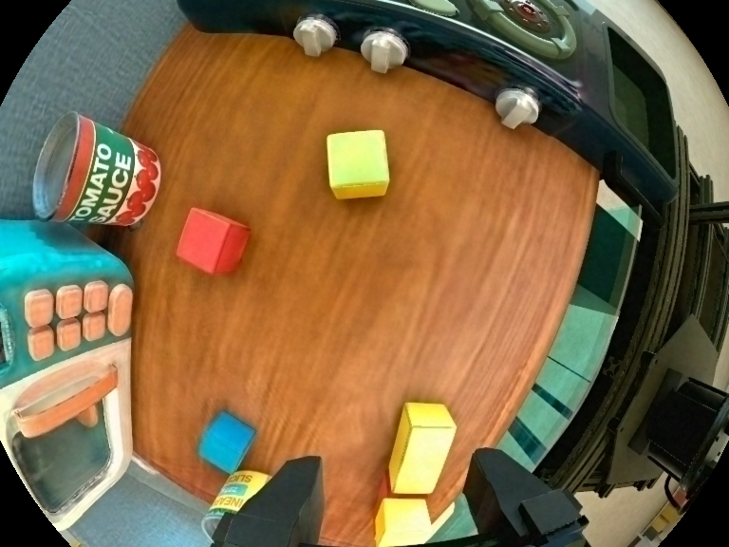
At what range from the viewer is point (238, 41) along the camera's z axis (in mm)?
149

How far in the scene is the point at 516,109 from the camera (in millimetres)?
128

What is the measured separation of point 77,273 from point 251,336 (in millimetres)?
119

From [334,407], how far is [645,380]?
269mm

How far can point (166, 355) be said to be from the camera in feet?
0.54

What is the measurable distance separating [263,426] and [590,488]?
0.40 metres

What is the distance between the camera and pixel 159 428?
0.17 metres

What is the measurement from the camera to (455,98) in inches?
6.01

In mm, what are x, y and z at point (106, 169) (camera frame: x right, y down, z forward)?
(-151, -61, 103)

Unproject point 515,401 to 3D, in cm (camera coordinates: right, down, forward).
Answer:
(11.0, 9.3, 16.6)

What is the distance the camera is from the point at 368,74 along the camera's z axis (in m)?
0.15

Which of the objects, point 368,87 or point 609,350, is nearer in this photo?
point 368,87

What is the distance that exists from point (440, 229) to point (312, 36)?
0.15 m

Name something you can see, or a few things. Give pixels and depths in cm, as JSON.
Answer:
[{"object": "tomato sauce can", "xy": [94, 177], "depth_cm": 9.5}, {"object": "long yellow block", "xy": [425, 437], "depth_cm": 13.7}, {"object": "blue block", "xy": [224, 447], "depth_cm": 13.8}, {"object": "red block", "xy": [218, 253], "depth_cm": 13.0}, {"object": "yellow cube", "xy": [359, 160], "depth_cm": 12.8}, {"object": "stove knob", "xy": [305, 32], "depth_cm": 12.2}]

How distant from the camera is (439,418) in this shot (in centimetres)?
14.6

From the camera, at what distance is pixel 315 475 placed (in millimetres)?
67

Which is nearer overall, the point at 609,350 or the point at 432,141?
the point at 432,141
